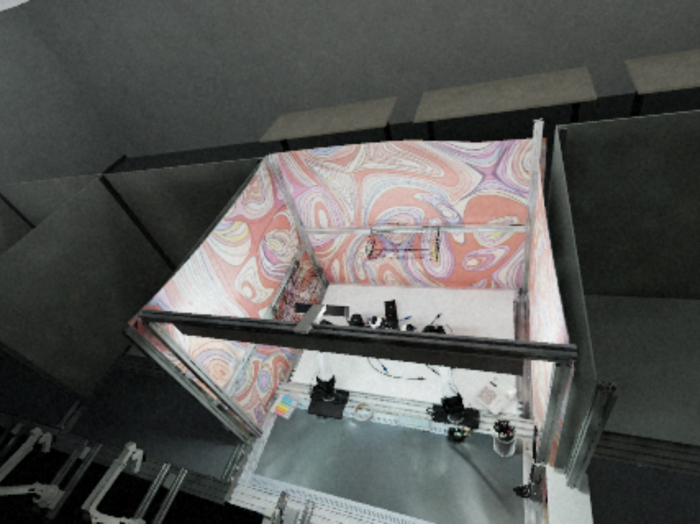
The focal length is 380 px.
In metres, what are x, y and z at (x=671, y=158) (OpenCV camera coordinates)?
(1.176, -0.381, 1.441)

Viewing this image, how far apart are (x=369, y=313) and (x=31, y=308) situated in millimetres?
1869

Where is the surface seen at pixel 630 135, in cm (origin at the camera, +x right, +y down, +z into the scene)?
(101.5, -46.1, 142.2)

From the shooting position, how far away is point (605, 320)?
186.4 cm

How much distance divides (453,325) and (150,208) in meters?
2.053

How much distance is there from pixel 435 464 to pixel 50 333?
217.8 centimetres

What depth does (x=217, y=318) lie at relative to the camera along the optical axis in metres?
1.148

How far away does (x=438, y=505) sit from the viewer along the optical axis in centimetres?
149.4

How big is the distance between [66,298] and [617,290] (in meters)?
3.017

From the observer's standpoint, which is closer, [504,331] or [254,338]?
[254,338]

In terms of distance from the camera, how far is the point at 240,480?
68.73 inches

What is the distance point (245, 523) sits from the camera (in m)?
2.314

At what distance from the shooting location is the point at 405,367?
6.380ft

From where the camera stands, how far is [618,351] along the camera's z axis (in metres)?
1.743

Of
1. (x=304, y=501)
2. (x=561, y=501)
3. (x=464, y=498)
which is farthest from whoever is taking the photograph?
(x=304, y=501)

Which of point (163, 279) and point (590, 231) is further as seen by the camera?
point (163, 279)

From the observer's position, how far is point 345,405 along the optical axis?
6.120 feet

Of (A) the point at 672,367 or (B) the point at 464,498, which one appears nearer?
(B) the point at 464,498

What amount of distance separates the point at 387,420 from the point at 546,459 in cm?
76.0

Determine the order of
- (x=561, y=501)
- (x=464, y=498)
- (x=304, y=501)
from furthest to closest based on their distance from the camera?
(x=304, y=501) > (x=464, y=498) > (x=561, y=501)

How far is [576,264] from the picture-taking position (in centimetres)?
100.3

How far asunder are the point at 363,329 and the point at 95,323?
218.5 centimetres

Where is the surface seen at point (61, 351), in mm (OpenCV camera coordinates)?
(-1691, 524, 2203)
